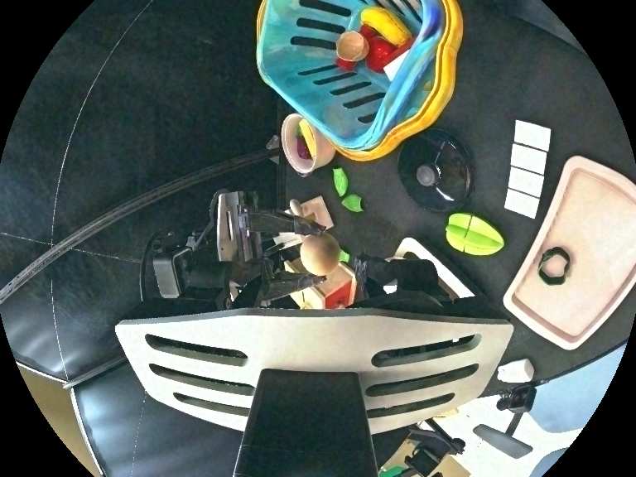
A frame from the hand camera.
the green toy vegetable at <480, 233> / the white sushi slice at <531, 178> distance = 9.0 centimetres
closest to lens, the spot at pixel <227, 50> or the dark pot lid at <441, 186> = The dark pot lid at <441, 186>
nearer to lens (the green toy vegetable at <480, 233> / the white sushi slice at <531, 178>) = The white sushi slice
